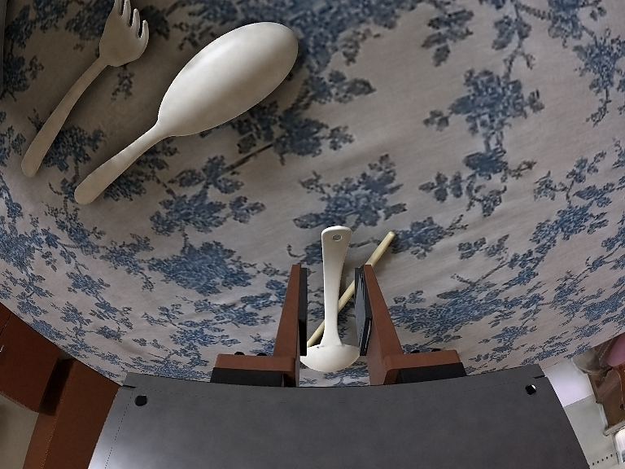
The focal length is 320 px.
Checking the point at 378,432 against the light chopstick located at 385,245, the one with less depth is the point at 378,432.
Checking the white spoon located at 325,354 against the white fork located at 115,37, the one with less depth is the white fork.
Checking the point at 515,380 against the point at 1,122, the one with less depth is the point at 515,380.
